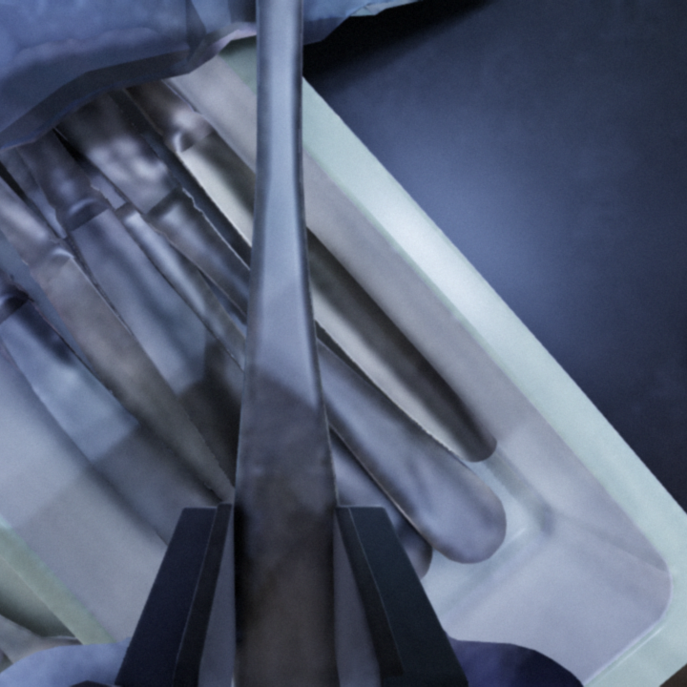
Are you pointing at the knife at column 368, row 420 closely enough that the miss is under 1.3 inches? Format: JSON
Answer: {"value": true}
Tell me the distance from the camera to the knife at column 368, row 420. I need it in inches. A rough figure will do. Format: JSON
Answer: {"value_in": 6}
